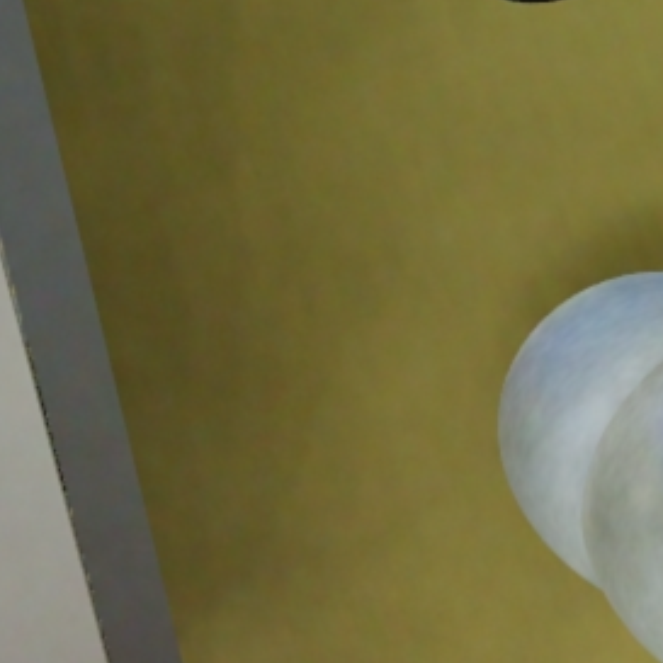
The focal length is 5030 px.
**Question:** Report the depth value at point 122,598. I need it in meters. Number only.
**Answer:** 1.31

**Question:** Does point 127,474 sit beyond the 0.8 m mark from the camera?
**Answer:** yes

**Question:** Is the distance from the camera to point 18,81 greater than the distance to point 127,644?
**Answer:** no

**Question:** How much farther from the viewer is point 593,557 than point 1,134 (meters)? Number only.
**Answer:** 0.31

